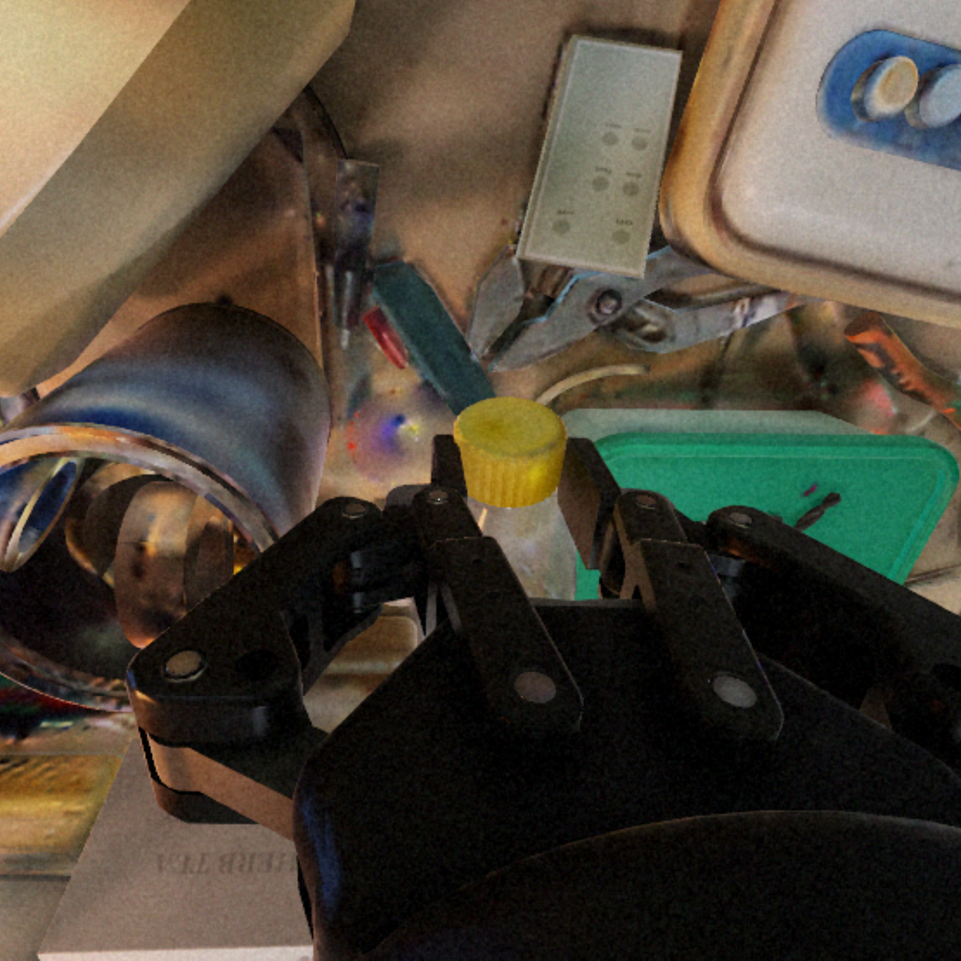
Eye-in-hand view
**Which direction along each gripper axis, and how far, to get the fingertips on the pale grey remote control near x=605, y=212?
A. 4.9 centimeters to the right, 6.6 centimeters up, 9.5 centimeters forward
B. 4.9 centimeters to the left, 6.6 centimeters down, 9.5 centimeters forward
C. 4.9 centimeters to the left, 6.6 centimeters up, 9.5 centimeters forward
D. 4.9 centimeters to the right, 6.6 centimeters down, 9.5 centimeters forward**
A

